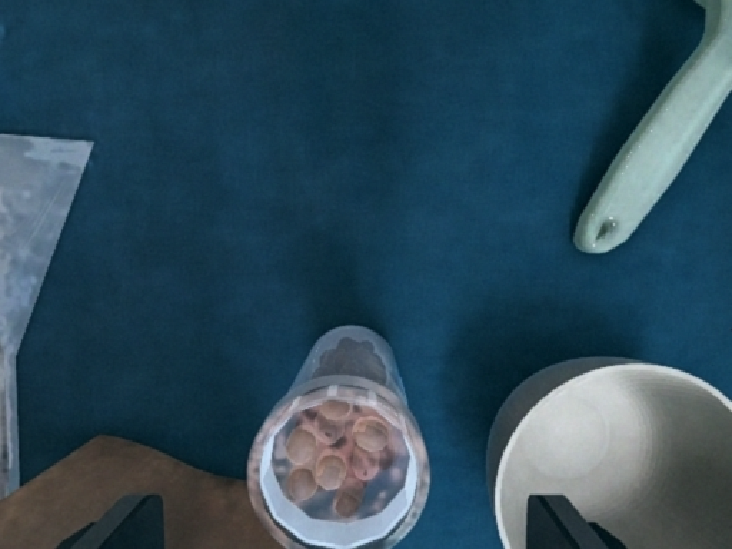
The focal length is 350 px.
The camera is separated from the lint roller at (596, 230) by 19.0cm.
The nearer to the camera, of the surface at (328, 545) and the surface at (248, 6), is the surface at (328, 545).
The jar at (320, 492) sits 11.7cm from the camera.
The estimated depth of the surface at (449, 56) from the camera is 19.7cm.
